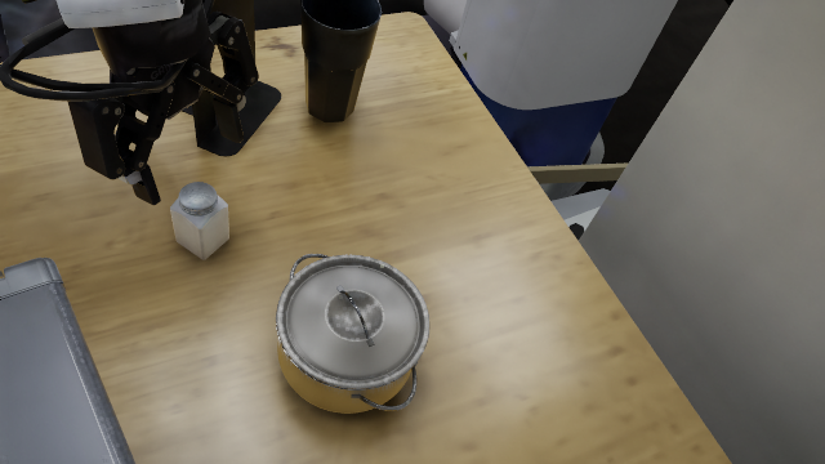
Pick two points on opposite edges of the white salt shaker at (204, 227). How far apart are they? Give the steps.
True span ~ 4.6 cm
Opposite edges: (174, 229), (229, 227)
Apparent span = sqrt((229 - 174)**2 + (229 - 227)**2) = 55 px
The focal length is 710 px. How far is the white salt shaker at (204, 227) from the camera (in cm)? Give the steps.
Depth = focal length * true span / apparent span = 710 * 4.6 / 55 = 59.4 cm
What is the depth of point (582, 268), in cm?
70.5
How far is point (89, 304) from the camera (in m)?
0.584
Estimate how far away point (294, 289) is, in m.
0.565
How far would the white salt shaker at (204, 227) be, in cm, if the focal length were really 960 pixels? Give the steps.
Depth = focal length * true span / apparent span = 960 * 4.6 / 55 = 80.3 cm
